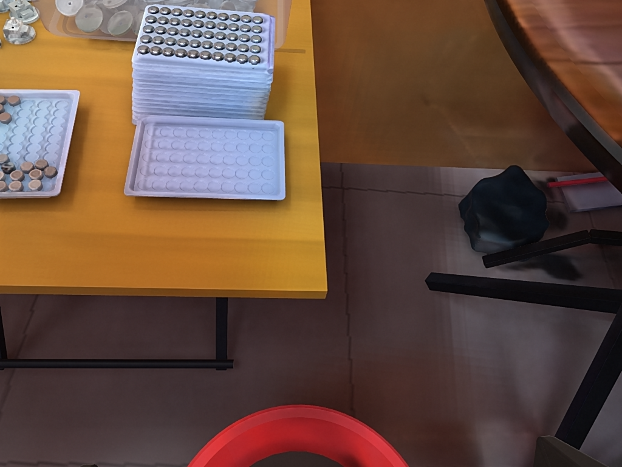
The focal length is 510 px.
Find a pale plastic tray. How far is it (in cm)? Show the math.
Position in the image: (180, 160)
Edge pixels: (130, 155), (284, 159)
Apparent size = sqrt((284 - 130)**2 + (159 - 155)**2) = 154 px
Actual size ~ 14.5 cm
Depth = focal length * actual size / apparent size = 510 * 14.5 / 154 = 48.0 cm
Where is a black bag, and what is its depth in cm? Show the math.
Position in the image: (488, 218)
Edge pixels: (462, 219), (547, 197)
Apparent size = sqrt((547 - 462)**2 + (219 - 197)**2) = 88 px
Actual size ~ 18.8 cm
Depth = focal length * actual size / apparent size = 510 * 18.8 / 88 = 109.0 cm
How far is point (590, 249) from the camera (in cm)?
116.7
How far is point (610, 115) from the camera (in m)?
0.286
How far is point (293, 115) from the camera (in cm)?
55.7
